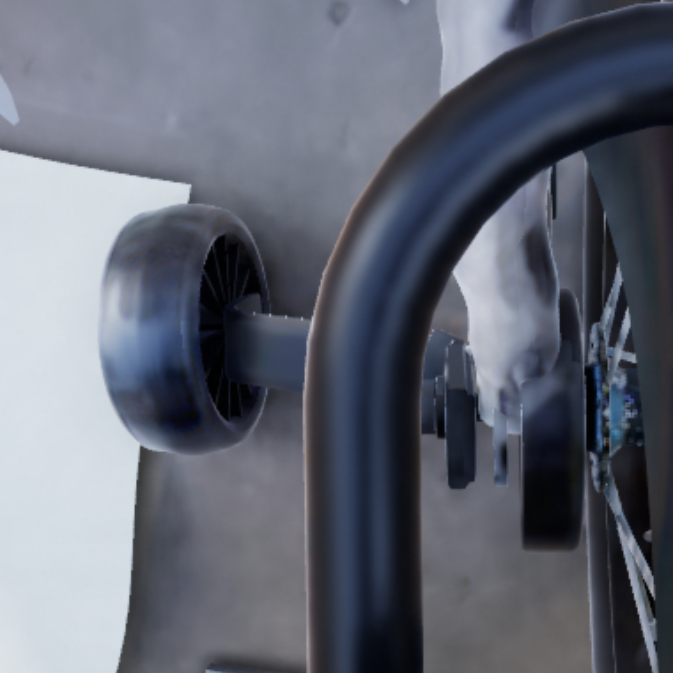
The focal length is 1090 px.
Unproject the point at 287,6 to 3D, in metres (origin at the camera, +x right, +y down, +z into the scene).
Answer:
(-0.022, -0.152, 0.509)

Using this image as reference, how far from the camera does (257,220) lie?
515 mm

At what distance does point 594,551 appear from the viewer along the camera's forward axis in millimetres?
447

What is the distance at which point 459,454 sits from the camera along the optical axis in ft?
1.05

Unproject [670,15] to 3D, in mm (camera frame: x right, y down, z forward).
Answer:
(26, -25, 81)

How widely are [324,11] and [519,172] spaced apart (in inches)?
17.47

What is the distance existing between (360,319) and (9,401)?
0.47 metres

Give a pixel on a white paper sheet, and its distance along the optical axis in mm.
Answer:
[2,333], 527 mm

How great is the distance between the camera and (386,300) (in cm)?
8.5

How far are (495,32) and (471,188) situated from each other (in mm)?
152

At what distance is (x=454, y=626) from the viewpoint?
1.671 ft

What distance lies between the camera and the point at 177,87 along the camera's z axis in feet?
1.70

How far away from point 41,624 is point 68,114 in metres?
0.24

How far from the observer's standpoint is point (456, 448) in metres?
0.32

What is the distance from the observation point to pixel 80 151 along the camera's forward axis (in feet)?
1.72
